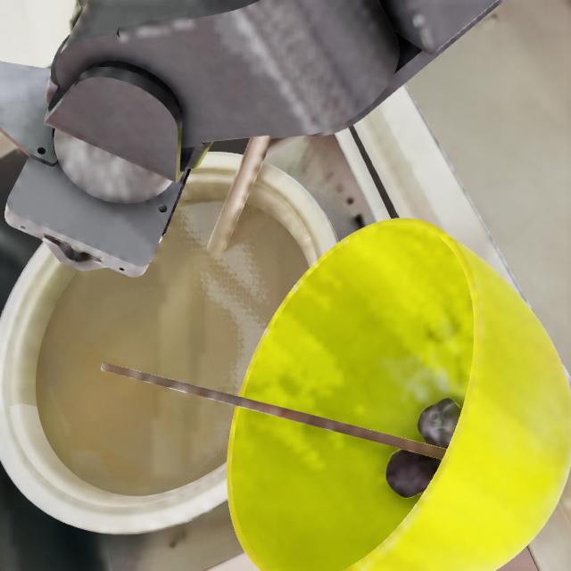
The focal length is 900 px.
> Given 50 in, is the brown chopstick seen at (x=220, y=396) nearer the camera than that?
yes
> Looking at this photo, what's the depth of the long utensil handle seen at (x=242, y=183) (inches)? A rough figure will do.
about 33 in
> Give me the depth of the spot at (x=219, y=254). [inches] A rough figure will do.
about 34 in
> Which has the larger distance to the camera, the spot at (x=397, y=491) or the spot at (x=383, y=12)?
the spot at (x=397, y=491)
